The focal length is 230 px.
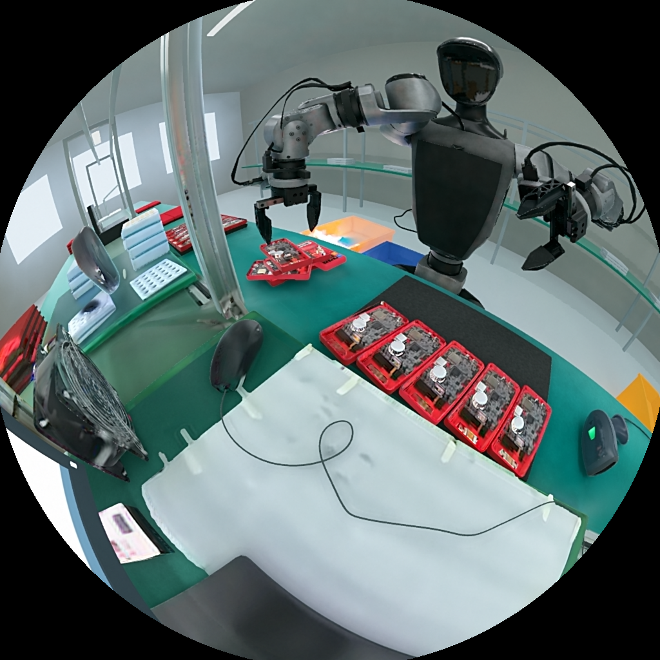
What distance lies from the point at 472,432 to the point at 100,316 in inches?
28.46

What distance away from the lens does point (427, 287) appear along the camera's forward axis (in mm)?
430

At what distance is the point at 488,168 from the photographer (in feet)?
0.855

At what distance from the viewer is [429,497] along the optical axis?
0.165m

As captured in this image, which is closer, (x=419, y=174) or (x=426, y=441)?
(x=426, y=441)

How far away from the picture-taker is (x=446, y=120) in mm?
267

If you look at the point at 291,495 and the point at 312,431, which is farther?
the point at 312,431

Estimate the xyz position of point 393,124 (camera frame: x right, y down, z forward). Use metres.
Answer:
(0.111, -0.358, 0.286)

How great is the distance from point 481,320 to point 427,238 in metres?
0.225

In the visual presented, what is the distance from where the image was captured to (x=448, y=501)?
15.9 cm

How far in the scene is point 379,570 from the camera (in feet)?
0.388

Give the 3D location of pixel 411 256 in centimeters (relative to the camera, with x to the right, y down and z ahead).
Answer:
(53.7, -48.2, 142.3)

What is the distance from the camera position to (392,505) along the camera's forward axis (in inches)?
6.43

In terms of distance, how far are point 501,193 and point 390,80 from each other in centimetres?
26.7

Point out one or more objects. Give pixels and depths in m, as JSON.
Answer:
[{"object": "white sheet", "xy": [366, 590], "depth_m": 0.104}, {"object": "black fan", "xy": [86, 431], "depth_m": 0.110}]

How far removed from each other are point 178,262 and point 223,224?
0.244 metres

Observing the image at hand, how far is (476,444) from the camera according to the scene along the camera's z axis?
210 millimetres

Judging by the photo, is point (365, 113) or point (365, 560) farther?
point (365, 113)
